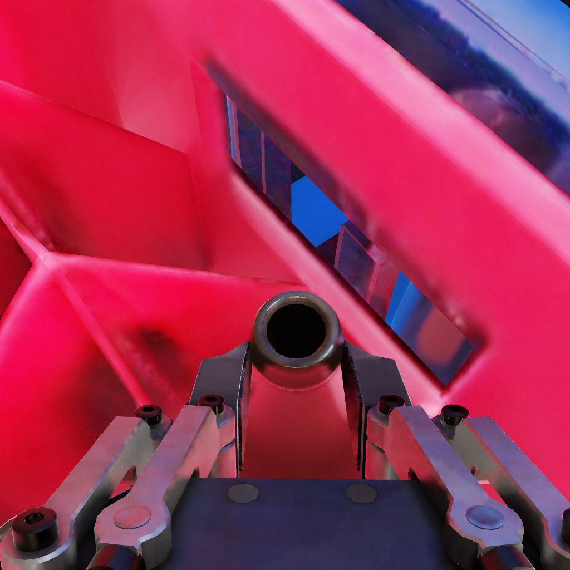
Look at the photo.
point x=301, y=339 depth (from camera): 21.0 centimetres
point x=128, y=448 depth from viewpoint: 11.8 centimetres
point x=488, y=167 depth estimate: 16.5 centimetres
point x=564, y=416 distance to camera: 19.3 centimetres
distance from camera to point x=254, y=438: 24.5 centimetres
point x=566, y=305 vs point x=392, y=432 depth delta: 3.2 centimetres
